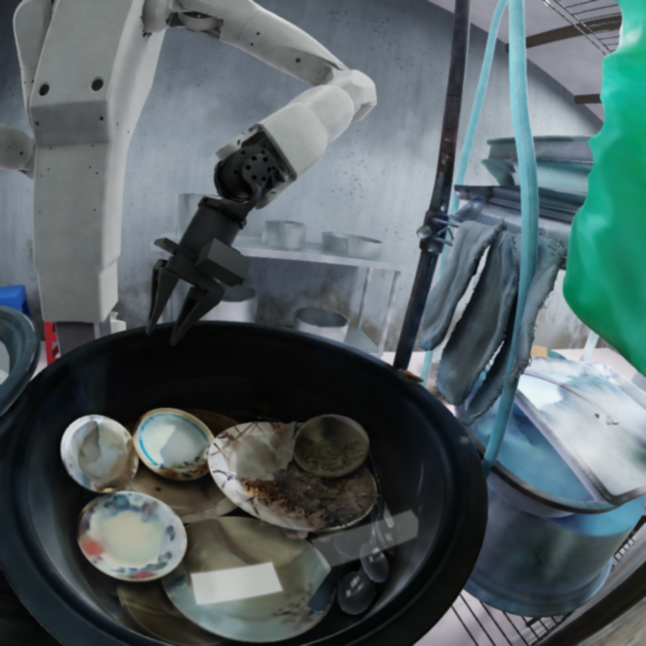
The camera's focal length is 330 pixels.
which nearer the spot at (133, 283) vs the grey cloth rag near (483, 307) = the grey cloth rag near (483, 307)
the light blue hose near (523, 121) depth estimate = 20.3 cm
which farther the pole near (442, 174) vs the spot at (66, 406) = the pole near (442, 174)
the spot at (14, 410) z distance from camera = 23.4 cm
